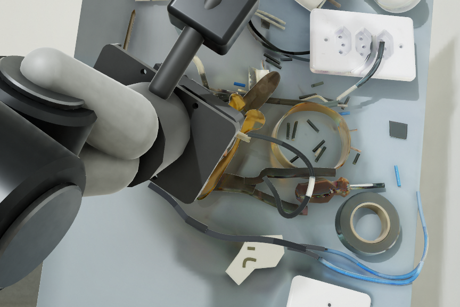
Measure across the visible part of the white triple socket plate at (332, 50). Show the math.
Physical size ≈ 11.7 cm
Edges: (309, 40), (414, 49)
Size in the image = sqrt((414 - 309)^2 + (49 - 40)^2) = 105 px
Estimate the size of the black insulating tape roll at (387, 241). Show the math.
Physical size ≈ 6.7 cm
Edges: (338, 238), (396, 210)
Size in the image = sqrt((396 - 338)^2 + (238 - 210)^2) = 64 px
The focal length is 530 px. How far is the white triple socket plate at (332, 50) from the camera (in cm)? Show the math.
Depth = focal length * physical size / size in the image = 530 * 11.7 / 105 = 59.1 cm
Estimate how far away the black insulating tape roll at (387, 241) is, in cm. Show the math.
Depth = focal length * physical size / size in the image = 530 * 6.7 / 64 = 55.5 cm
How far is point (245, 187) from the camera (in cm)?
54.6
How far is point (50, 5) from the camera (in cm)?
137.1
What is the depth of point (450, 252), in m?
0.929
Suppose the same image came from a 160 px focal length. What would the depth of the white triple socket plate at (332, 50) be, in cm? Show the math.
Depth = focal length * physical size / size in the image = 160 * 11.7 / 105 = 17.8 cm
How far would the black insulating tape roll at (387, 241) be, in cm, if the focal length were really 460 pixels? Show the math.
Depth = focal length * physical size / size in the image = 460 * 6.7 / 64 = 48.2 cm
